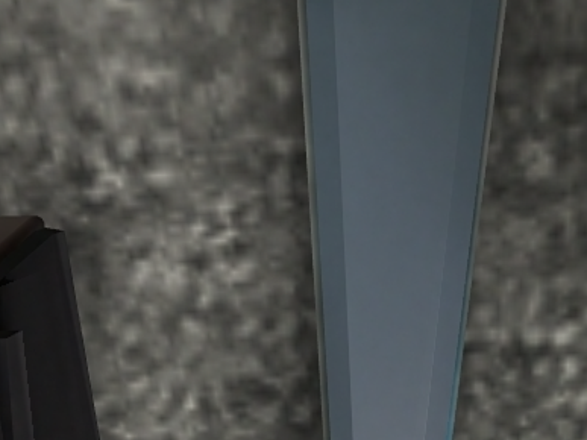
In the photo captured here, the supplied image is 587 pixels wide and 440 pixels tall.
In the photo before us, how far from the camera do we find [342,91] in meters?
0.049

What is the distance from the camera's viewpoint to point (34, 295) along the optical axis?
56 millimetres

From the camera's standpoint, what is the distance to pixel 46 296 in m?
0.058

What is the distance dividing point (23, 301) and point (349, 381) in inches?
0.78

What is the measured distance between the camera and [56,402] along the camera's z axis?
0.059 metres

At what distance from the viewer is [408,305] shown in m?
0.053

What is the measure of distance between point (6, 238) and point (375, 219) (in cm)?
2.4

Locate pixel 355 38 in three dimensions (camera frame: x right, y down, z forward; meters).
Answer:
(0.003, -0.010, 0.048)

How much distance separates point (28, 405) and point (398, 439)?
0.022 meters

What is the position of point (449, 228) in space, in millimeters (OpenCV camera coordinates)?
(9, 0, 52)

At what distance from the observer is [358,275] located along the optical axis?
5.3cm

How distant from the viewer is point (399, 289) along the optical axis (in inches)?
2.09

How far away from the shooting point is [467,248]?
5.2 centimetres

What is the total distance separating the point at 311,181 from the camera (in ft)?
0.173

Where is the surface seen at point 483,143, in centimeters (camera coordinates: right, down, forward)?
(1.1, -0.4, 5.0)
